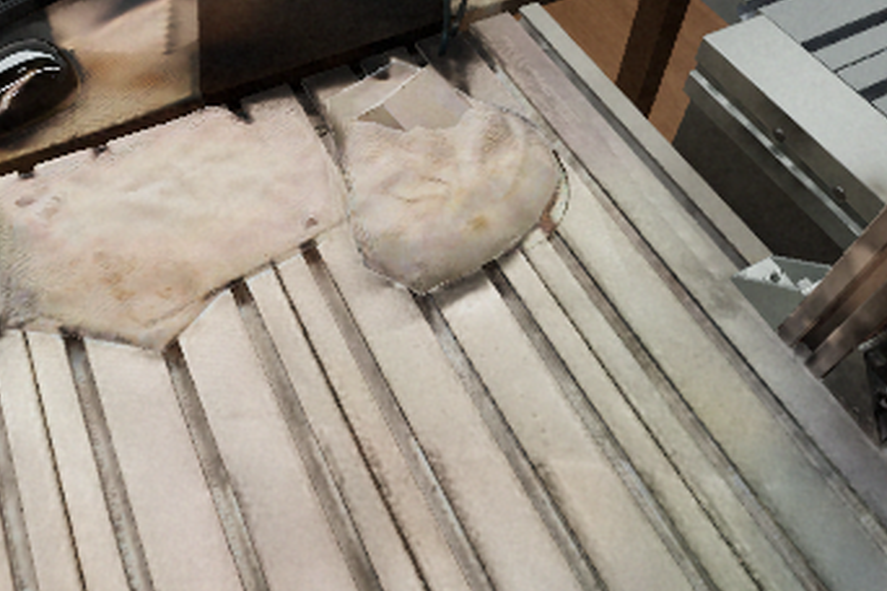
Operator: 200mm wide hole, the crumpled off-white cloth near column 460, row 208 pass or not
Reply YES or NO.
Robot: YES.
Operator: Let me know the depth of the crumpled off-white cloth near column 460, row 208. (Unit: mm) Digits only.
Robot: 377
